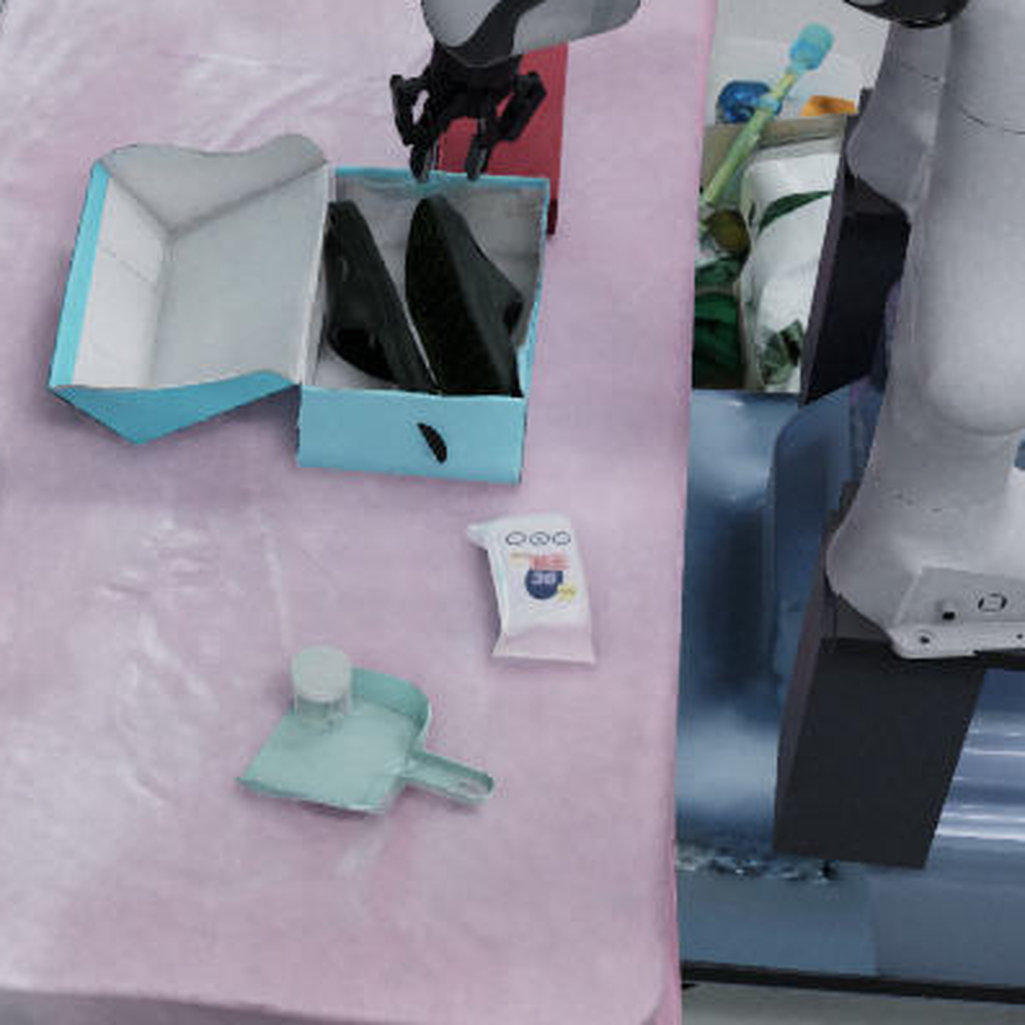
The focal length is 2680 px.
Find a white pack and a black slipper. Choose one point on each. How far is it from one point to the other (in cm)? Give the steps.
White pack: at (527, 595), depth ~ 222.0 cm
Black slipper: at (450, 262), depth ~ 235.3 cm
Gap across the image ~ 30.7 cm
Depth gap = 235.3 - 222.0 = 13.3 cm
Straight-line distance = sqrt(gap across the image**2 + depth gap**2) = sqrt(30.7**2 + 13.3**2) = 33.5 cm
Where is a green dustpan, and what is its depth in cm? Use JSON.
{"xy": [383, 757], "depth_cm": 217.5}
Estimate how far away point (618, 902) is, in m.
2.10
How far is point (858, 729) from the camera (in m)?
2.33
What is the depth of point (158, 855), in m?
2.13
